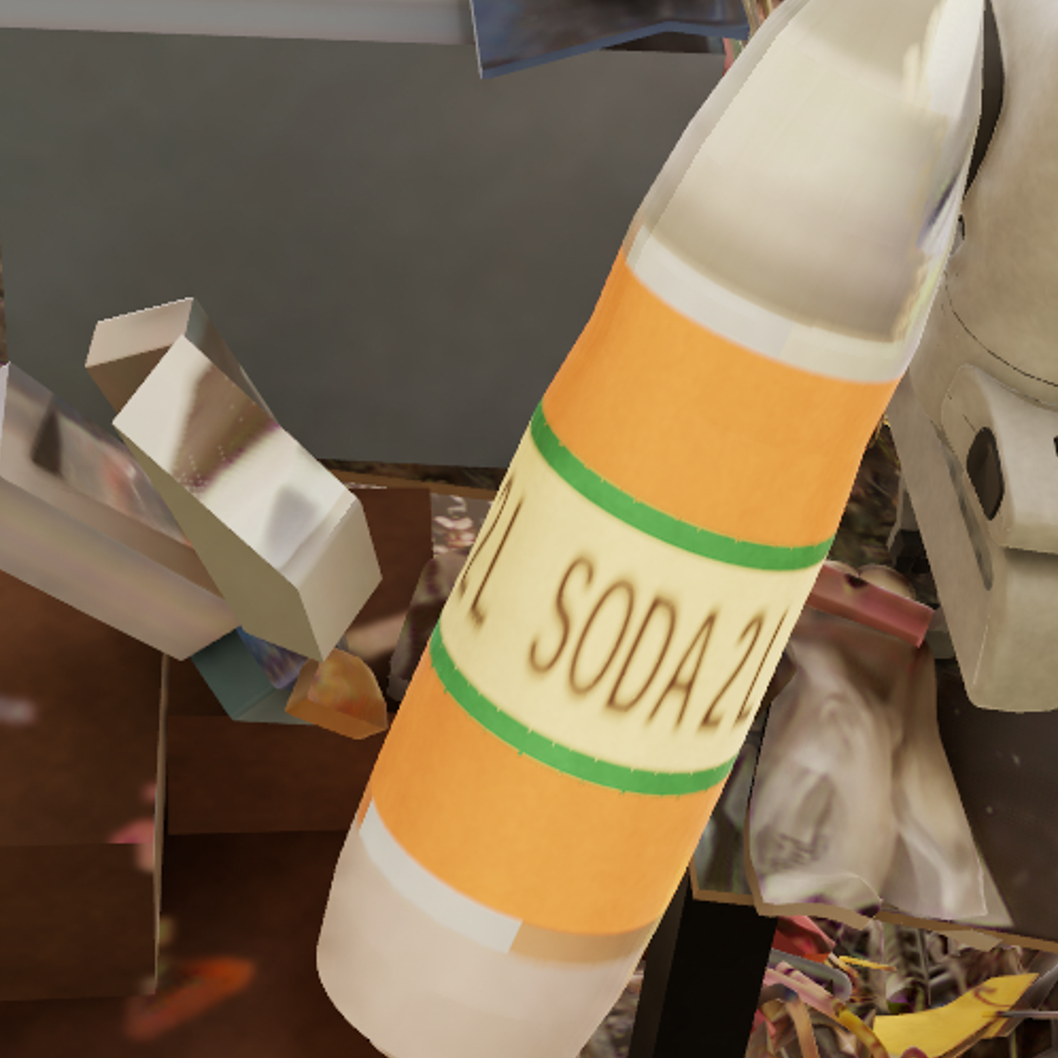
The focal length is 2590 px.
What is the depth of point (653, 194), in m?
0.831
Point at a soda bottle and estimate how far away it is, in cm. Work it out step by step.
Position in the image: (434, 931)
Edge pixels: (518, 445), (815, 580)
Apparent span = sqrt((815 - 518)^2 + (580 - 445)^2) = 326 px
Real span ≈ 10.7 cm
Distance from the camera = focal length * real span / apparent span = 2590 * 10.7 / 326 = 85.0 cm
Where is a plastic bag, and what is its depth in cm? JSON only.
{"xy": [865, 723], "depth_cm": 99.4}
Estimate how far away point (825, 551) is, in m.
0.858
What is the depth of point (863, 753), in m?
0.987
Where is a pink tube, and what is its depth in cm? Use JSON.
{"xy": [840, 600], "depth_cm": 102.4}
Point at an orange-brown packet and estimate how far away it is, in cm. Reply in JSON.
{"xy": [323, 704], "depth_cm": 88.5}
